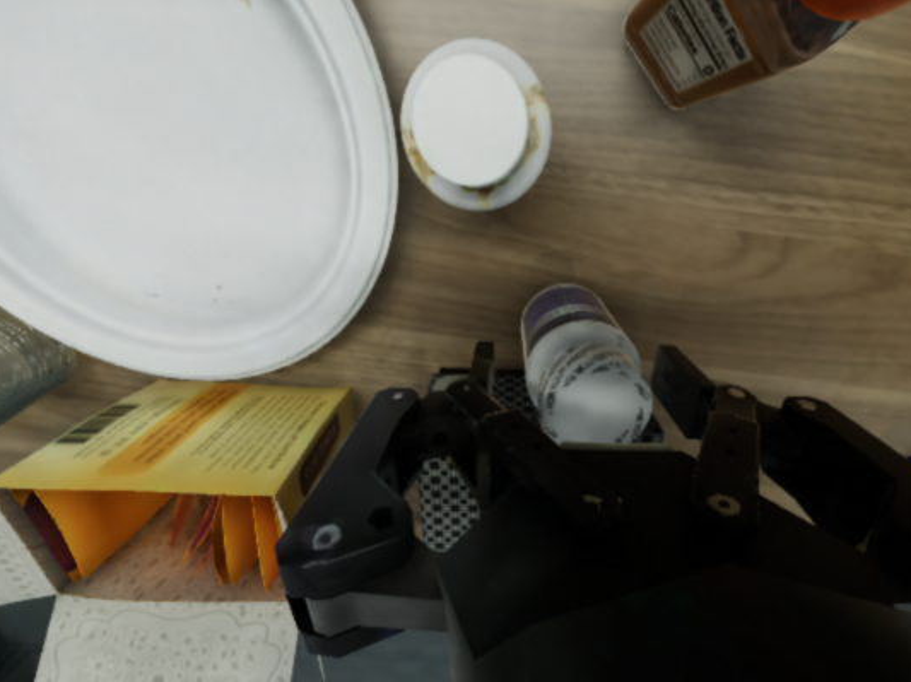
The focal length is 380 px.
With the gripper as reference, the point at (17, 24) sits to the left.
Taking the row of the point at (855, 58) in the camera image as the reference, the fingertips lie below it.
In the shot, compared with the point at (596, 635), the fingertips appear higher.
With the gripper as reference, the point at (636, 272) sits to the right.
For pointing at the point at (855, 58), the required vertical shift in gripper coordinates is up.
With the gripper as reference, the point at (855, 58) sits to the right.
